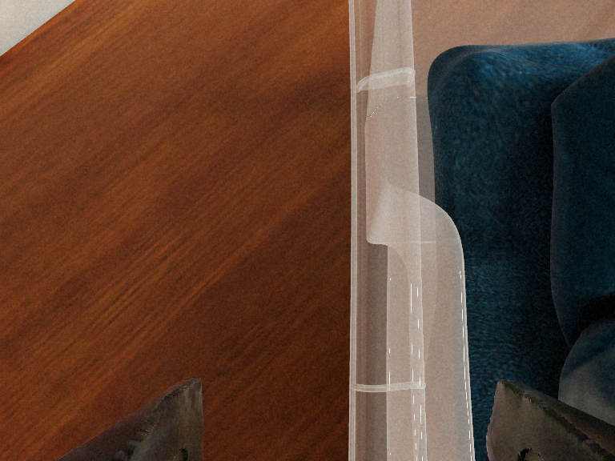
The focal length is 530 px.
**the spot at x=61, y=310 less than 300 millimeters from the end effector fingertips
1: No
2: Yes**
2

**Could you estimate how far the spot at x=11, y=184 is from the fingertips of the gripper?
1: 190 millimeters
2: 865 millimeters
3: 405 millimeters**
1

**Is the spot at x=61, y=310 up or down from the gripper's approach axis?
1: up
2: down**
2

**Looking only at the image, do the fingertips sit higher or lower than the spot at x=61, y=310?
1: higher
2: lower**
2

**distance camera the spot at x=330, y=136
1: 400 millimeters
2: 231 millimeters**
2

